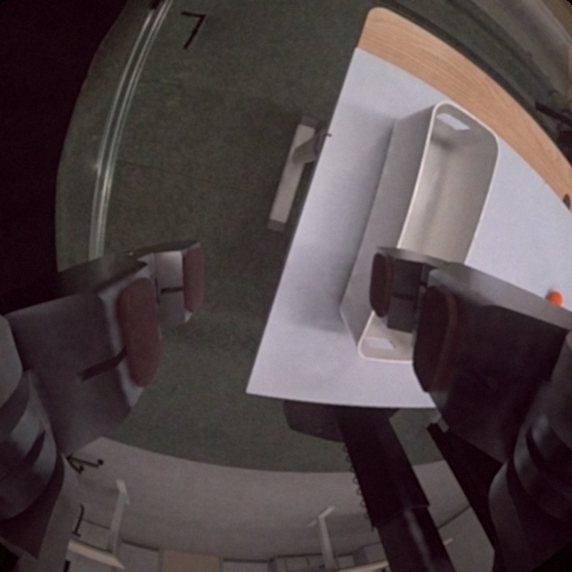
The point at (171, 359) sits 46.0 inches from the camera.
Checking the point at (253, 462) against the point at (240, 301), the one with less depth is the point at (240, 301).
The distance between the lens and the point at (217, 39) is 27.2 inches.
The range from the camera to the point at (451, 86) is 10.8 inches.
